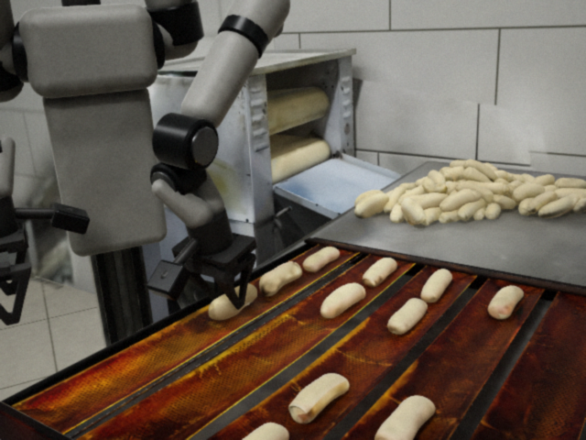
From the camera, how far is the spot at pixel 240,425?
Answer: 62.3 centimetres.
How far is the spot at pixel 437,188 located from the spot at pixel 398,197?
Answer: 9.9 centimetres.
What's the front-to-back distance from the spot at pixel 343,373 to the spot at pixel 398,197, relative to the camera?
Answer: 65.2 centimetres.
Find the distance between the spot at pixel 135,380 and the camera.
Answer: 71.4 centimetres.
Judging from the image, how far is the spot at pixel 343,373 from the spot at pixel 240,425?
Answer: 16.3 centimetres.
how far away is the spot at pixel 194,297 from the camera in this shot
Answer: 173.5 centimetres.
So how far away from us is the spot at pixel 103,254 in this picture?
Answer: 119.2 centimetres.
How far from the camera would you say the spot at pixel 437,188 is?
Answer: 132.2 centimetres.
